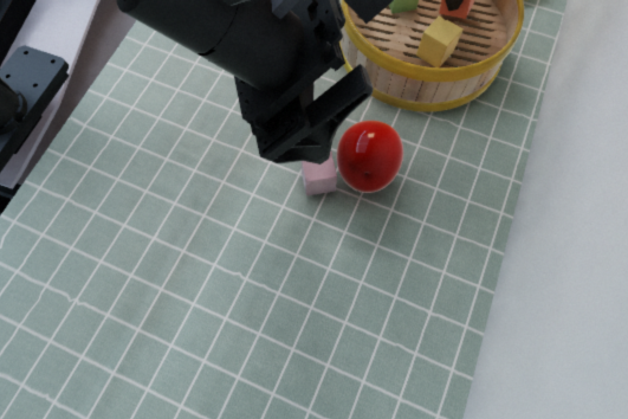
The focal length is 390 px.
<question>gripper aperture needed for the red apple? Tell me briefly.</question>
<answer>Maybe 6.8 cm.</answer>
